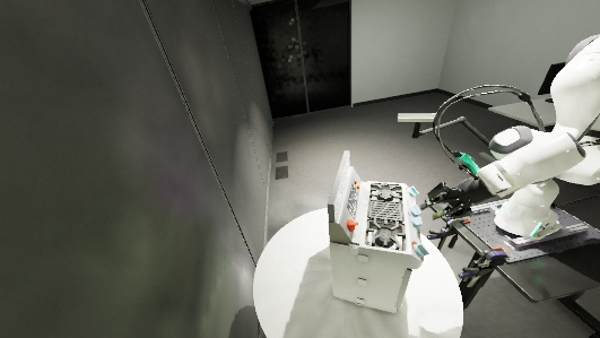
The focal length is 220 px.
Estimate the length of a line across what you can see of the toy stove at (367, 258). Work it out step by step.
True size ≈ 51.7 cm
Opposite edges: (354, 302), (392, 183)
Apparent size = sqrt((392 - 354)^2 + (302 - 183)^2) = 125 px
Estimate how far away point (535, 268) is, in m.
0.866
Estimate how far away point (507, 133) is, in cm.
59.1
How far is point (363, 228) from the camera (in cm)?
74.6
